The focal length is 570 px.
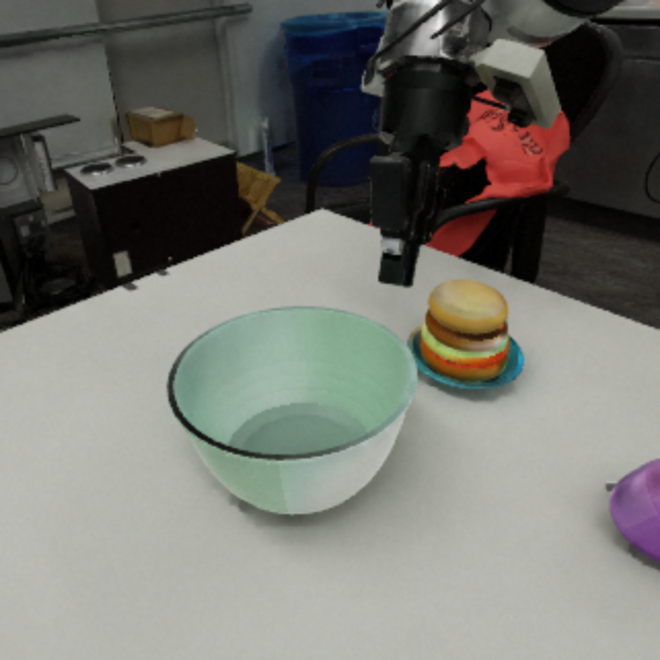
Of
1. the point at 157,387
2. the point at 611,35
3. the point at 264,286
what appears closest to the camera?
the point at 157,387

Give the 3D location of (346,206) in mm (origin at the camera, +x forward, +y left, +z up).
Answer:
(1631, -44, 357)

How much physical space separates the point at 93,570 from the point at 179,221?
79.46 inches

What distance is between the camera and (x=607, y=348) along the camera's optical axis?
527 millimetres

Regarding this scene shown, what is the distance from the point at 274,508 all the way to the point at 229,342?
5.17 inches

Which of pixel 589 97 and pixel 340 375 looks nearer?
pixel 340 375

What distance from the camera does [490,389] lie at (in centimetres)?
48.4

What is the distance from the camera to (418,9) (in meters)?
0.451

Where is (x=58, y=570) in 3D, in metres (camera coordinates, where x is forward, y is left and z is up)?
(0.351, 0.166, -0.145)

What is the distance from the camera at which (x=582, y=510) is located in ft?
1.263

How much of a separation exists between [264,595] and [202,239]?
2125 mm

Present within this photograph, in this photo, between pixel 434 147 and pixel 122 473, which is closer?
pixel 122 473

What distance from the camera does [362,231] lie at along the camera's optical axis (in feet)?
2.465

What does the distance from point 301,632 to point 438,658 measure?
72 millimetres

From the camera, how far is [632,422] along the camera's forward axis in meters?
0.450

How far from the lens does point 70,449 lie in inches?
17.08

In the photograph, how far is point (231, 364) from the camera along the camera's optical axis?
439mm
